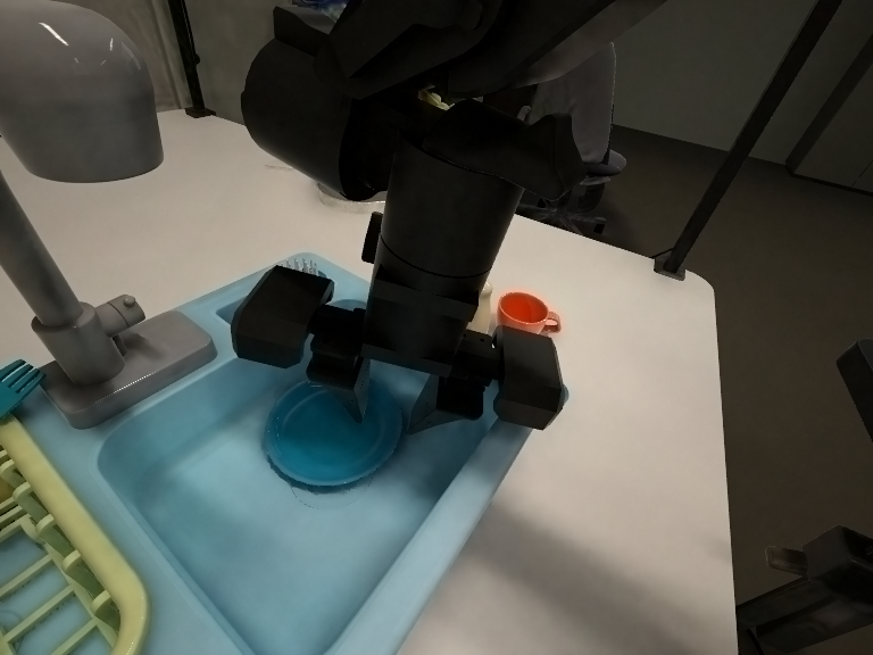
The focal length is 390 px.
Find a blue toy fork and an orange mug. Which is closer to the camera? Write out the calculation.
Blue toy fork: pixel (13, 395), depth ≈ 20.5 cm
Orange mug: pixel (531, 316), depth ≈ 47.5 cm
Compare the depths: 20.5 < 47.5
Closer: blue toy fork
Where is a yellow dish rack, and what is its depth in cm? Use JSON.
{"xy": [79, 533], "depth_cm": 17.2}
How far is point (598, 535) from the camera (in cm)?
30.4
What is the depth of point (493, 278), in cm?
55.9
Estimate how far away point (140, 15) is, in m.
0.820
